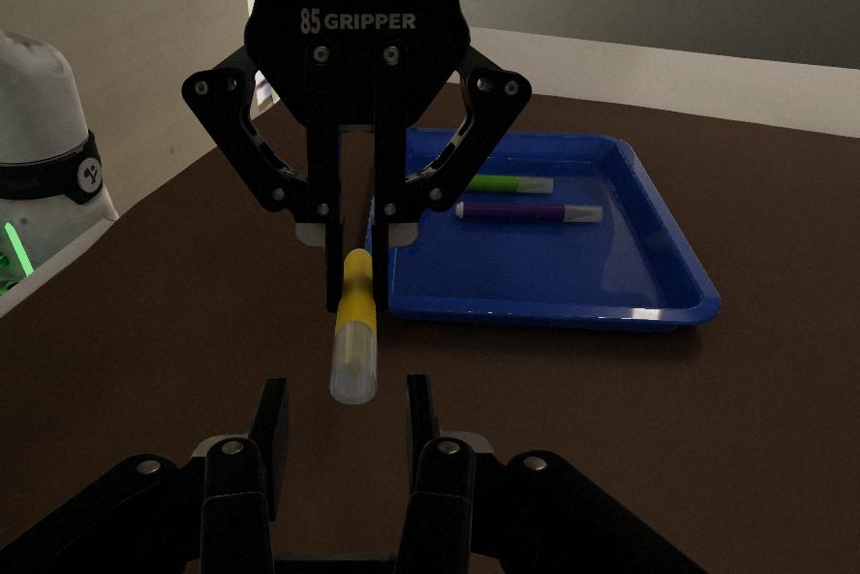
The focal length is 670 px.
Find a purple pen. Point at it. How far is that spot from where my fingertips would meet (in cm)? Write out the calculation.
Where the fingertips would meet: at (346, 403), depth ≈ 19.4 cm
Purple pen: at (505, 212), depth ≈ 62.1 cm
Forward = object depth - fingertip depth = 62.1 - 19.4 = 42.7 cm
Right of the fingertips ≈ 13.6 cm
Down from the fingertips ≈ -9.4 cm
Straight-line distance = √(forward² + right² + down²) = √(42.7² + 13.6² + (-9.4)²) = 45.8 cm
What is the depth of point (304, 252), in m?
0.590
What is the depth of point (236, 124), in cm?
24.9
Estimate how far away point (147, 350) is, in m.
0.486
